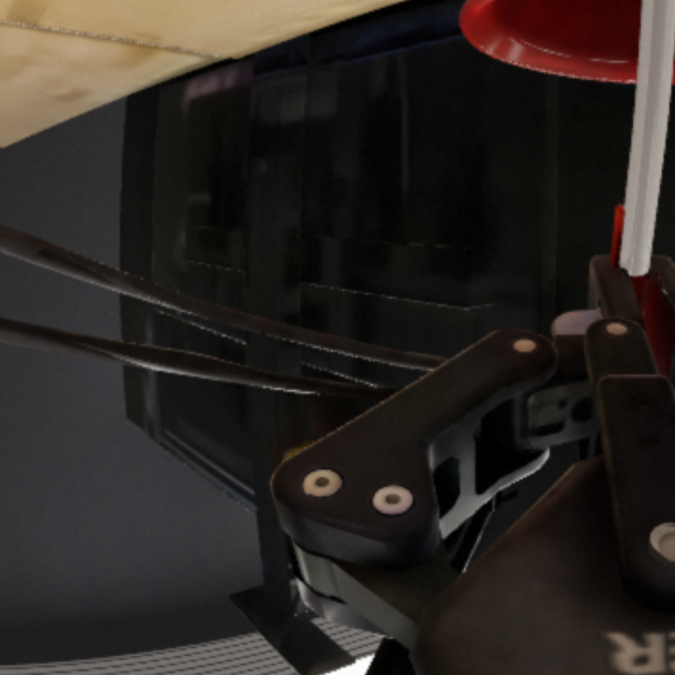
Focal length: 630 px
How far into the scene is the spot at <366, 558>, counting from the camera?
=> 8.1 centimeters
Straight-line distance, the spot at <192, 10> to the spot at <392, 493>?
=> 37.5 centimeters
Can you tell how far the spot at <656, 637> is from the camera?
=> 5.8 centimeters
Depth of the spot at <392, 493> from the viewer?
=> 8.2 centimeters
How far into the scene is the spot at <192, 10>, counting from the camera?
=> 36.2 centimeters
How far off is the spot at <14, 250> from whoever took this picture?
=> 11.0 centimeters
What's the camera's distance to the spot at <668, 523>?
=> 6.4 centimeters
